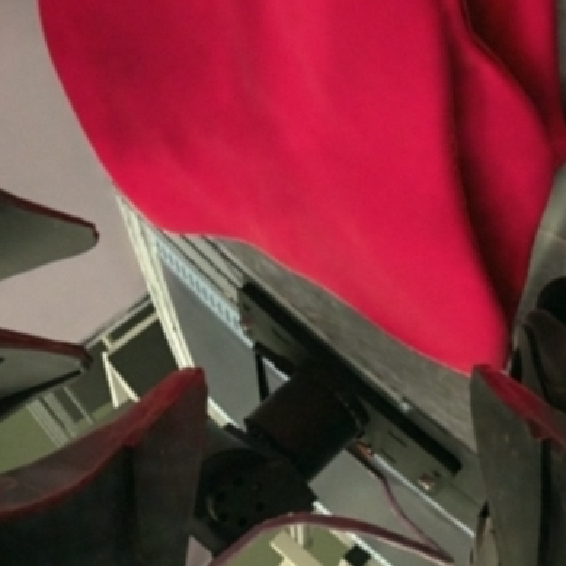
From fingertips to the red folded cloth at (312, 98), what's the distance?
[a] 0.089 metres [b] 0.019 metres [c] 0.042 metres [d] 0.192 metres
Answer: [a] 0.089 metres
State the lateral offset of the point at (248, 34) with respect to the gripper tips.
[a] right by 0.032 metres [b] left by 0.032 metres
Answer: [b] left by 0.032 metres
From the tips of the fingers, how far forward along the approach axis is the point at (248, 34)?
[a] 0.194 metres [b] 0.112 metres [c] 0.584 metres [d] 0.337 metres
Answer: [b] 0.112 metres
